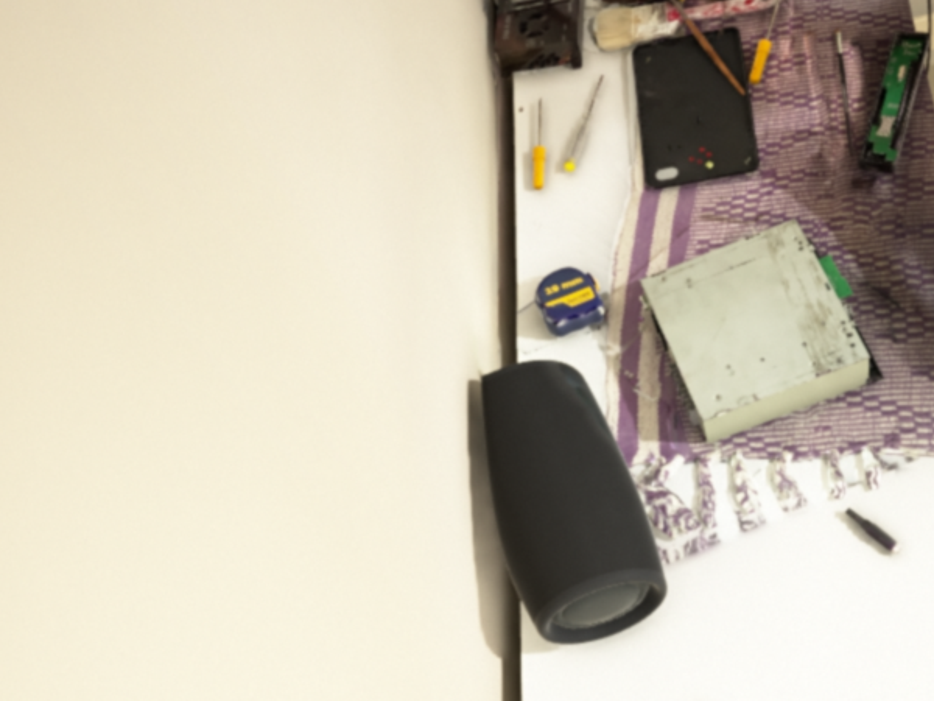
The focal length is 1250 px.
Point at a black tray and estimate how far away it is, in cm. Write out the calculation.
Location: (673, 108)
Endpoints: (638, 116), (750, 99)
Apparent size = √((750 - 638)² + (116 - 99)²) = 113 px
Actual size ≈ 12.2 cm
Distance = focal length · actual size / apparent size = 1250 · 12.2 / 113 = 135.0 cm
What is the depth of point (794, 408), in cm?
117.7
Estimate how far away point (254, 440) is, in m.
0.664
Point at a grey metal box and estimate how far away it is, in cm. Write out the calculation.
Location: (738, 326)
Endpoints: (669, 365), (852, 293)
Apparent size = √((852 - 669)² + (365 - 293)²) = 197 px
Actual size ≈ 18.3 cm
Distance = focal length · actual size / apparent size = 1250 · 18.3 / 197 = 116.1 cm
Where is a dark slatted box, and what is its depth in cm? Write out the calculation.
Location: (548, 47)
Endpoints: (495, 33), (583, 23)
Apparent size = √((583 - 495)² + (33 - 23)²) = 89 px
Actual size ≈ 10.2 cm
Distance = focal length · actual size / apparent size = 1250 · 10.2 / 89 = 143.3 cm
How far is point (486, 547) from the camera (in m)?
1.153
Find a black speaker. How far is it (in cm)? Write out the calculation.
Location: (548, 460)
Endpoints: (517, 363), (609, 636)
Apparent size = √((609 - 517)² + (636 - 363)²) = 288 px
Actual size ≈ 25.8 cm
Distance = focal length · actual size / apparent size = 1250 · 25.8 / 288 = 112.0 cm
